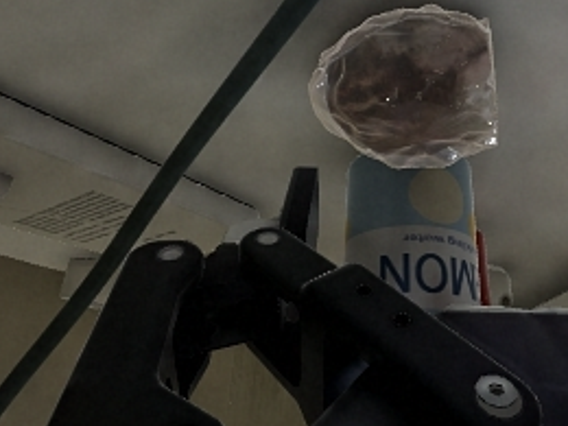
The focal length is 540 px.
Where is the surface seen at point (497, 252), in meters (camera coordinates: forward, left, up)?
(0.417, -0.170, -0.031)

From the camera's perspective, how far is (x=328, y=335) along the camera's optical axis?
0.311 feet

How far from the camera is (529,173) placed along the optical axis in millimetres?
289

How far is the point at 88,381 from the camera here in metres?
0.086

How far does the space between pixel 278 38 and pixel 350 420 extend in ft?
0.387

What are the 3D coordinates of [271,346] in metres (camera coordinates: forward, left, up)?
(0.121, 0.002, -0.028)

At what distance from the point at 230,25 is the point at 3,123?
118 millimetres

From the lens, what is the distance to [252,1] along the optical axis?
18.8 centimetres

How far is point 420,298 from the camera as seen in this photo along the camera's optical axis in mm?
227

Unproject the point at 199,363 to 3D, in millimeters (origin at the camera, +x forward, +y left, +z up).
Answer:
(119, 16, -30)

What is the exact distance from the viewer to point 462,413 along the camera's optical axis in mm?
71

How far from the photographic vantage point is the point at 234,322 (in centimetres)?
11.7

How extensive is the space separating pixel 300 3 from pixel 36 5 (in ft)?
0.349

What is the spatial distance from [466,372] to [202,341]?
0.191 feet

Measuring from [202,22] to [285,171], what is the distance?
0.405 ft

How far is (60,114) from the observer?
0.275 m

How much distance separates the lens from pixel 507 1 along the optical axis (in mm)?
172
